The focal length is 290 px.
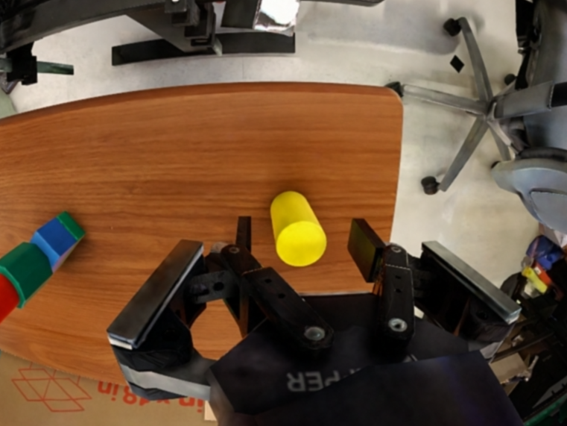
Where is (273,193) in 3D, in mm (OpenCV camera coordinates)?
(-7, -15, 218)

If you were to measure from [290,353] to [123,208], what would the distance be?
19.5 cm

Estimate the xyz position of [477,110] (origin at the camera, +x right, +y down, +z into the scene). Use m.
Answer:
(0.668, -0.332, 0.793)

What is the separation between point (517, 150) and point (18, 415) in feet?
3.779

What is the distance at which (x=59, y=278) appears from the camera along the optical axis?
0.757 feet

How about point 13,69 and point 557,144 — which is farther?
point 557,144

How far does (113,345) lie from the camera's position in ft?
0.210

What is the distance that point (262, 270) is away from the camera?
101mm

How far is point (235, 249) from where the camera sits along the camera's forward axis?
0.392ft

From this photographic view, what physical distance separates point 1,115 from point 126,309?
128.1 centimetres

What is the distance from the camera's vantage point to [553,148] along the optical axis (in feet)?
1.211

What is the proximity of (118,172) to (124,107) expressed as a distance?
5.2 cm

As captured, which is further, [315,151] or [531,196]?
[531,196]

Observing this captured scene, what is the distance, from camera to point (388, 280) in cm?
9.9

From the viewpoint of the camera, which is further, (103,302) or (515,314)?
(103,302)

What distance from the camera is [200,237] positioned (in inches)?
8.91

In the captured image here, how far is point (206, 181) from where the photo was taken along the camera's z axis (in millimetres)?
210
